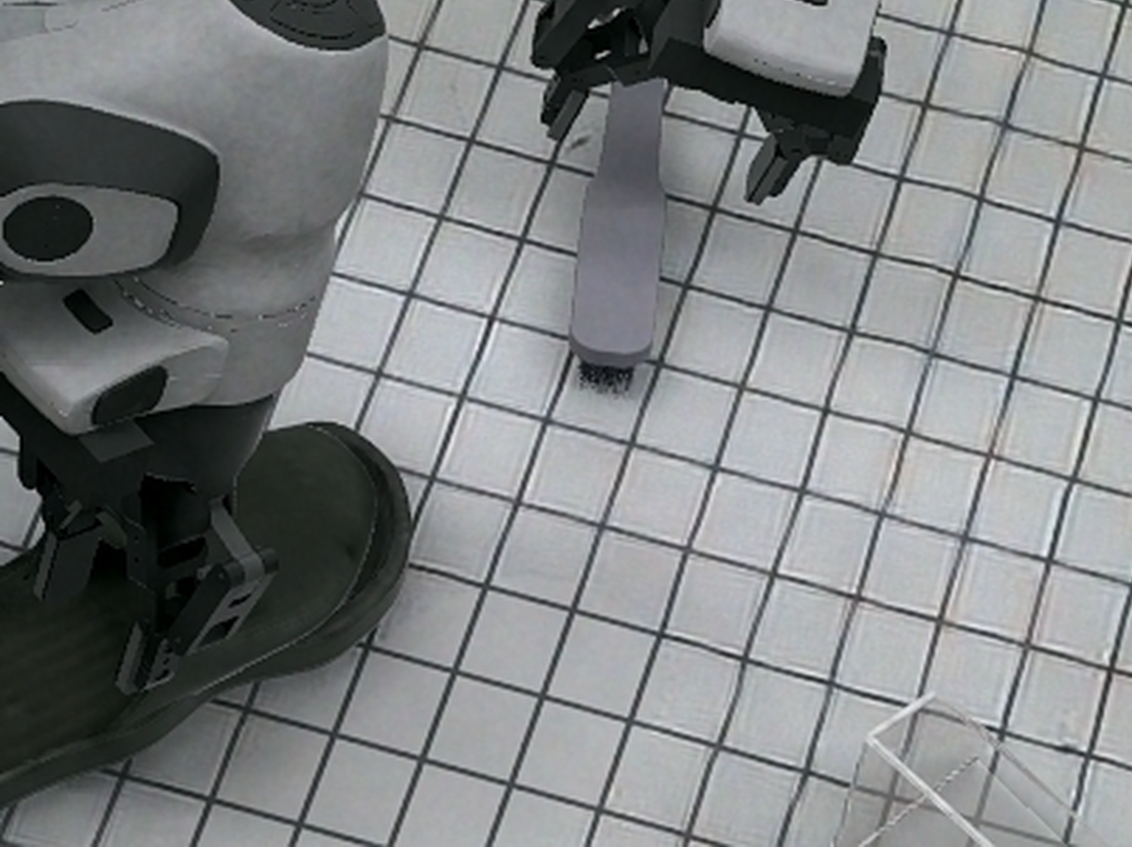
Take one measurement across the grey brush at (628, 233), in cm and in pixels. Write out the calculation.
True span ≈ 3.7 cm
Endpoints: (580, 228), (663, 237)
Apparent span = √((663 − 580)² + (237 − 228)²) = 83 px
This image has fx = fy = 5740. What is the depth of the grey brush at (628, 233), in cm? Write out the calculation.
Depth = focal length × true span ÷ apparent span = 5740 × 3.7 ÷ 83 = 255.9 cm
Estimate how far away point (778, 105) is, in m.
2.348
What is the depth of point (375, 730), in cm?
240.0
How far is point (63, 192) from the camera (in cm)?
204.0
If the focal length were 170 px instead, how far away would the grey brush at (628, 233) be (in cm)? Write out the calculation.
Depth = focal length × true span ÷ apparent span = 170 × 3.7 ÷ 83 = 7.6 cm
